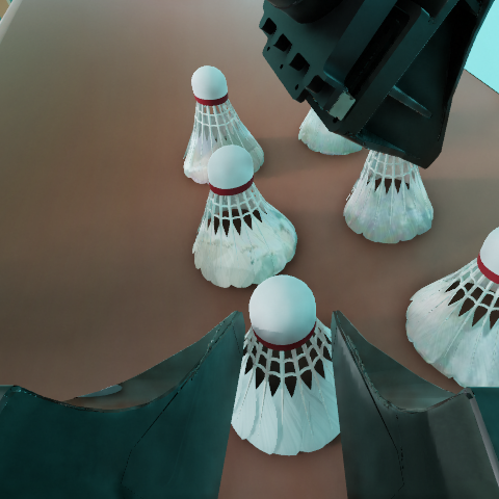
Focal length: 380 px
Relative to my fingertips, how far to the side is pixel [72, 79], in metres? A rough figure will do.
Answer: 0.23 m left
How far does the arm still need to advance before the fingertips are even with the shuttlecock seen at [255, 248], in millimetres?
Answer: About 61 mm
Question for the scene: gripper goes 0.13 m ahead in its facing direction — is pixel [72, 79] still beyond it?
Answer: Yes
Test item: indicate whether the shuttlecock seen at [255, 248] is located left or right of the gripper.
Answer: Left
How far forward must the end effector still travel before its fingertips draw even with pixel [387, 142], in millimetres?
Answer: About 78 mm
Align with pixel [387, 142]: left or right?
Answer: Right
